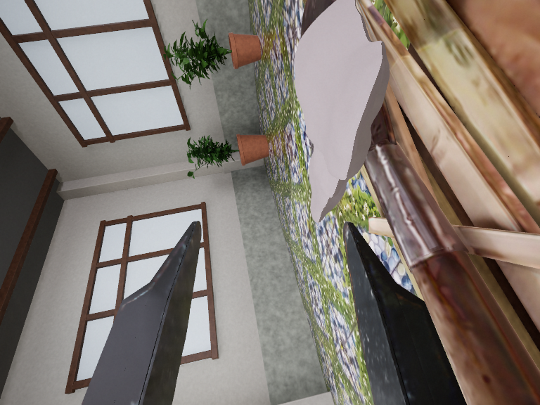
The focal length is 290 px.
1. what's the real distance the spot at (453,299) to the spot at (286,88)
Reply in plain English.
Taking depth into account, the spot at (453,299) and the spot at (286,88) are 188.8 cm apart.
2. Ranking the flat grey sheet located at (331,107) and the spot at (286,88) by distance from the camera, which comes out farther? Reply in plain English.
Of the flat grey sheet located at (331,107) and the spot at (286,88), the more distant from the viewpoint is the spot at (286,88).
3. i need the depth for the spot at (436,265)
Reply in plain English.
From the viewpoint of this photo, the spot at (436,265) is 16.0 cm away.
4. Estimate the distance that separates the flat grey sheet located at (331,107) and the spot at (472,76). Reply in plain English.
The distance separating the flat grey sheet located at (331,107) and the spot at (472,76) is roughly 8.4 cm.
